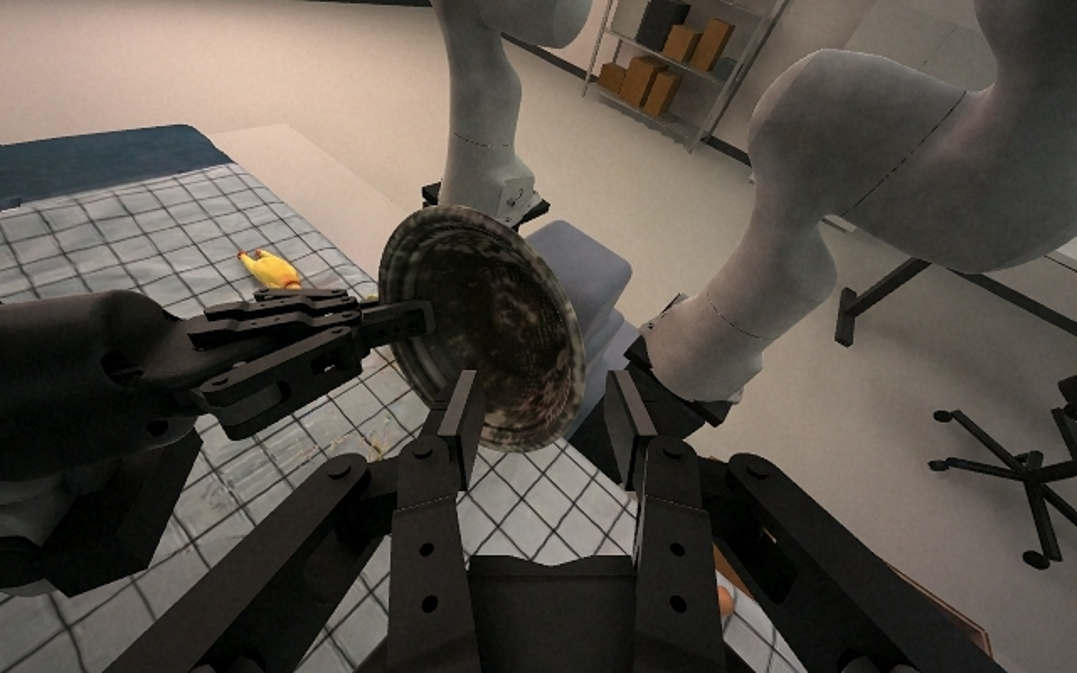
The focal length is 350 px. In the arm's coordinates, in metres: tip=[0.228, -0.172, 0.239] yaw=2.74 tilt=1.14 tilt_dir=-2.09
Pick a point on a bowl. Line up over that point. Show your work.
Bowl: pixel (480, 291)
Where the gripper would land: (472, 536)
Offset right in the image ≈ -0.029 m, after correcting for the viewing angle (in raw pixels, the point is right of the landing spot)
Offset up in the image ≈ 0.092 m
Image right, in the arm's axes = (cos(yaw), sin(yaw)) = (cos(2.74), sin(2.74)) = (-0.920, 0.391)
Image up, in the arm's axes = (-sin(yaw), cos(yaw)) = (-0.391, -0.920)
Move = offset right × image right + offset up × image up = -0.029 × (-0.920, 0.391) + 0.092 × (-0.391, -0.920) = (-0.009, -0.096) m
Goal = tip + move = (0.228, -0.172) + (-0.009, -0.096) = (0.219, -0.268) m
Distance to move = √((-0.009)² + (-0.096)²) = 0.096 m
Lined up already (within 0.02 m)? 0.096 ≥ 0.02, so no
